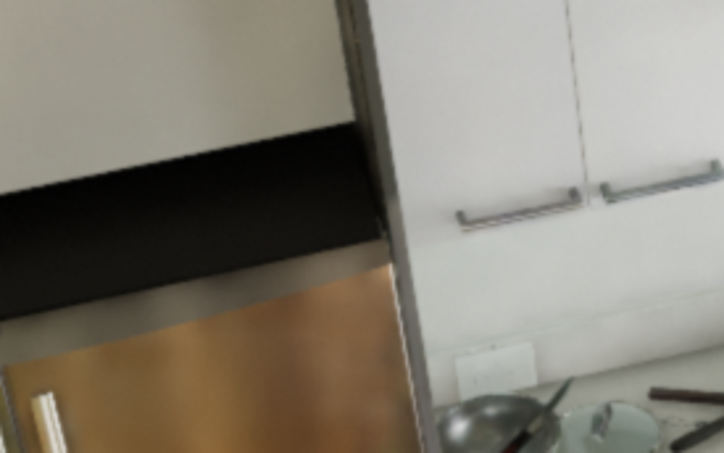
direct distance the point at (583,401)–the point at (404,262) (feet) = 3.5
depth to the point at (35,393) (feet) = 10.7
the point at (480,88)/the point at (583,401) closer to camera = point at (480,88)
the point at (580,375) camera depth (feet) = 14.6
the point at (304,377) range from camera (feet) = 10.9
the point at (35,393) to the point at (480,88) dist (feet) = 2.8
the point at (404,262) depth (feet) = 11.2
